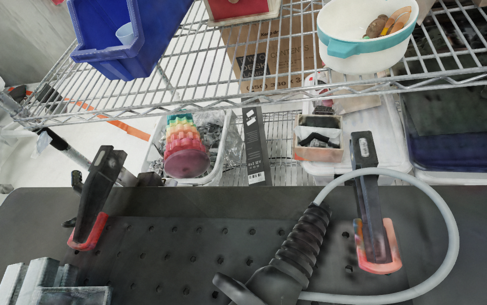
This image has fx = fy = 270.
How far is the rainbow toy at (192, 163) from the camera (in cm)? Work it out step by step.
Real size ≈ 15.4 cm
Edge pixels: (164, 163), (210, 163)
Size in pixels = 210 - 164 = 46 px
Distance = focal length · real size / size in pixels = 270 · 15.4 / 46 = 90.4 cm
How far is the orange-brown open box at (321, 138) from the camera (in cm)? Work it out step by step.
Real size ≈ 13.9 cm
Edge pixels: (293, 137), (343, 139)
Size in pixels = √((343 - 293)² + (139 - 137)²) = 50 px
Distance = focal length · real size / size in pixels = 270 · 13.9 / 50 = 75.1 cm
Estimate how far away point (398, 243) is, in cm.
20.0
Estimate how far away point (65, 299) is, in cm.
22.2
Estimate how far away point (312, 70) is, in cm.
41.4
